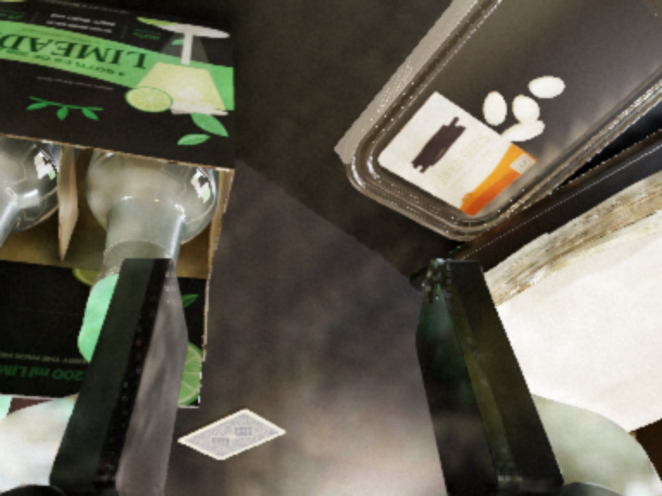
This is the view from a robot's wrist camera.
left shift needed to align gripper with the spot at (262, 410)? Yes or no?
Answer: Yes.
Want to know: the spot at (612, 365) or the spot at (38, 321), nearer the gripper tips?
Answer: The spot at (38, 321).
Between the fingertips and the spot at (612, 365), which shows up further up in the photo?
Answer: The fingertips.
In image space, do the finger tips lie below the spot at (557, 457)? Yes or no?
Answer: No.
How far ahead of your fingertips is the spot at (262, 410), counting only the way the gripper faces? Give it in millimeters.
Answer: 226 mm.
